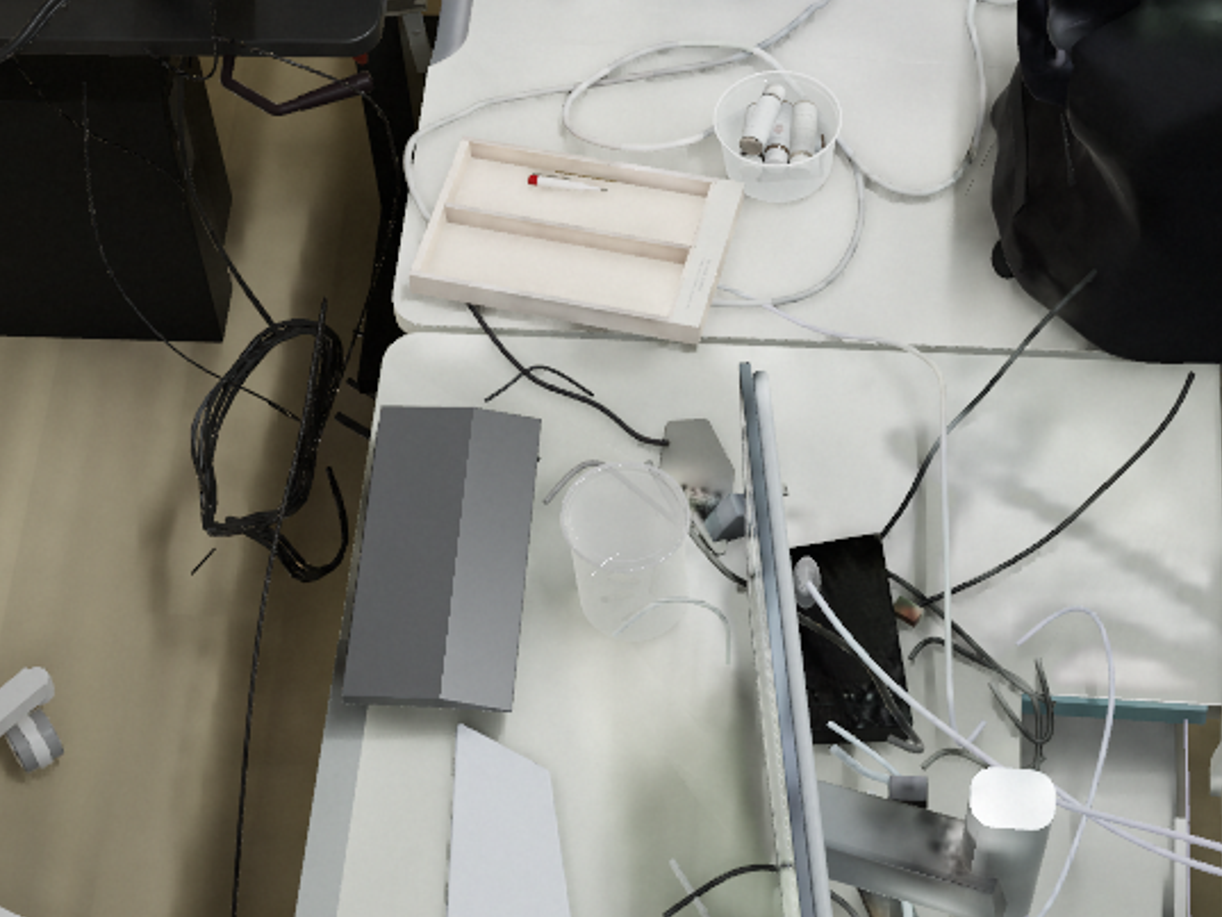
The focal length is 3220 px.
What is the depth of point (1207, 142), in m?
2.65
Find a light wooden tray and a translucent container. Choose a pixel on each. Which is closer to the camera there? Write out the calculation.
Light wooden tray: at (531, 249), depth ≈ 308.6 cm
Translucent container: at (636, 522), depth ≈ 273.7 cm
Compare the depths: 273.7 < 308.6
Closer to the camera: translucent container
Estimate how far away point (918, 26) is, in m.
3.18
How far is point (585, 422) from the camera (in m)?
2.97
